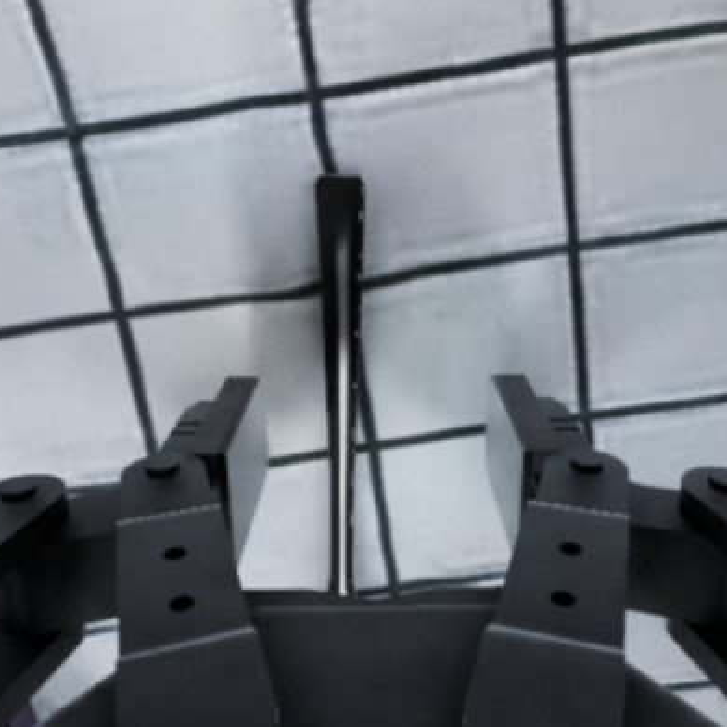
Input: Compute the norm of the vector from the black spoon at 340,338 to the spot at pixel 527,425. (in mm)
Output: 48 mm
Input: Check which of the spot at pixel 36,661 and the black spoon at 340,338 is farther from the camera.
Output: the black spoon at 340,338
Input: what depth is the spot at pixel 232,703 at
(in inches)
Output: 2.5 in
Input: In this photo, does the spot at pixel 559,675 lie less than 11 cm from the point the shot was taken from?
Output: yes
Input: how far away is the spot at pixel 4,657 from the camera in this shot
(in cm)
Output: 10.8 cm
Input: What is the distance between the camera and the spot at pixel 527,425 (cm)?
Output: 13.0 cm
